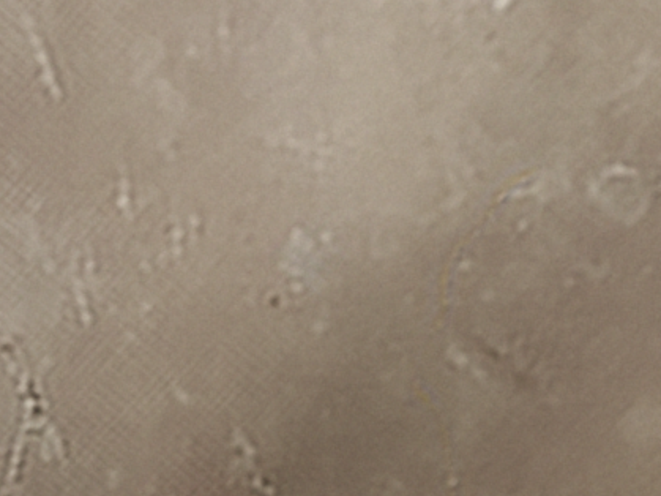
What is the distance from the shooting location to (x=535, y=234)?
11.4 centimetres

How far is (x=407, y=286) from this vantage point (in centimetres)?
11.4

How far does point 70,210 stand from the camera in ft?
0.357

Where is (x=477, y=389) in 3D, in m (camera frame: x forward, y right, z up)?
(0.119, 0.015, -0.014)

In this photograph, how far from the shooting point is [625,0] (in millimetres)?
107

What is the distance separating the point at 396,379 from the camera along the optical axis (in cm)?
11.8

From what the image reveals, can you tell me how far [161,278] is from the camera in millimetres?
112

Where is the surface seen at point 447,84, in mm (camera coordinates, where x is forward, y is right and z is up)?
(108, 11, 15)

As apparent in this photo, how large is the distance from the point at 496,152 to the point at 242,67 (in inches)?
1.00

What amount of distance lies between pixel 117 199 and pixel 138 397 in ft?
0.068

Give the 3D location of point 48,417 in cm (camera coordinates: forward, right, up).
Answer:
(11.6, -2.9, -1.7)

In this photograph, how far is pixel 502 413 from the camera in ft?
0.393

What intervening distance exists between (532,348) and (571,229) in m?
0.013

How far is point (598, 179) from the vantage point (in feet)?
0.369

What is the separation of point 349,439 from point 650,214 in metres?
0.037

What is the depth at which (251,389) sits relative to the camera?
117 millimetres
